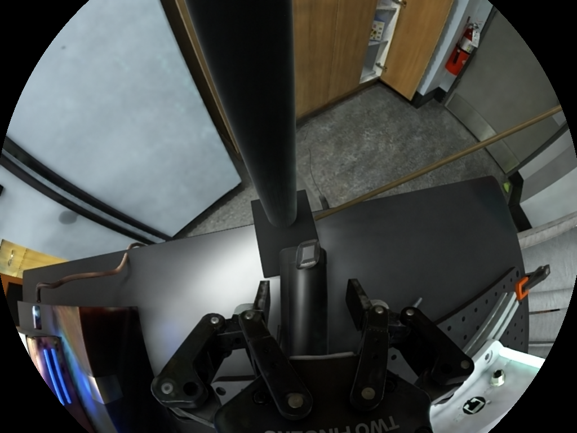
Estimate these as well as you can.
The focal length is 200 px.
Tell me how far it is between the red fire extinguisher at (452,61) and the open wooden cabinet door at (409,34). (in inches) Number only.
15.6
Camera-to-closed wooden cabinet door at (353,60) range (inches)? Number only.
36.3
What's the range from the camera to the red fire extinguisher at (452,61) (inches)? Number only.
31.6
